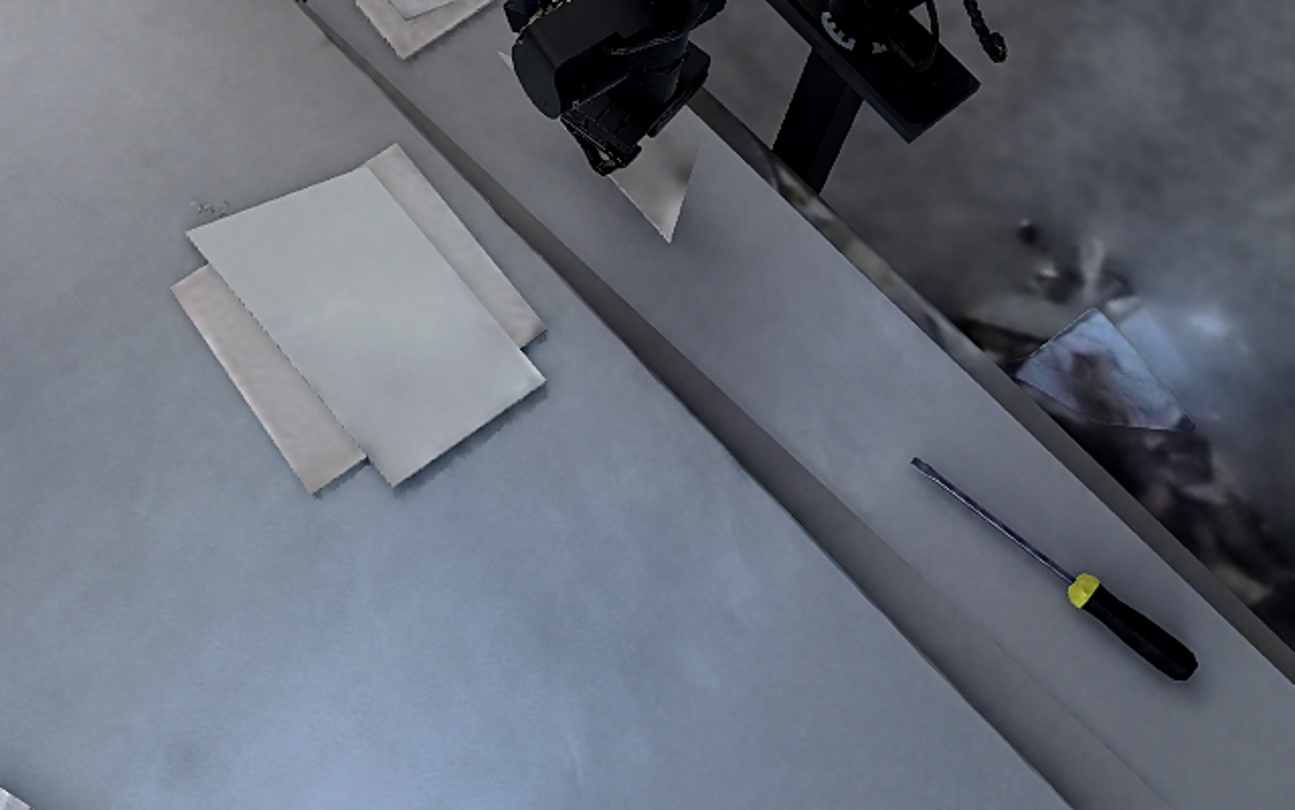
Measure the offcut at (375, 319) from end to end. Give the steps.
Physical size: about 23.7 cm
Edges: (277, 198), (469, 435)
Apparent size = sqrt((469 - 277)^2 + (435 - 198)^2) = 305 px
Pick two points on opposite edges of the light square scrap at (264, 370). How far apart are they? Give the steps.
Physical size: about 19.3 cm
Edges: (195, 271), (339, 477)
Apparent size = sqrt((339 - 195)^2 + (477 - 271)^2) = 251 px
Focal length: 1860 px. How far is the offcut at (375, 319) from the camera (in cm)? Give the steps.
Distance from the camera = focal length * physical size / apparent size = 1860 * 23.7 / 305 = 144.5 cm
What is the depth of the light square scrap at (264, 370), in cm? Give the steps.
Distance from the camera = focal length * physical size / apparent size = 1860 * 19.3 / 251 = 143.0 cm
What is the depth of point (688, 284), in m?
1.456
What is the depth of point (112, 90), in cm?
143.1
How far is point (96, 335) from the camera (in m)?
1.354
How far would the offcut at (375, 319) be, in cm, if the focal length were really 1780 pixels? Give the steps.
Distance from the camera = focal length * physical size / apparent size = 1780 * 23.7 / 305 = 138.3 cm
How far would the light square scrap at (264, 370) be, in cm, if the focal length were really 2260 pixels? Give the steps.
Distance from the camera = focal length * physical size / apparent size = 2260 * 19.3 / 251 = 173.8 cm
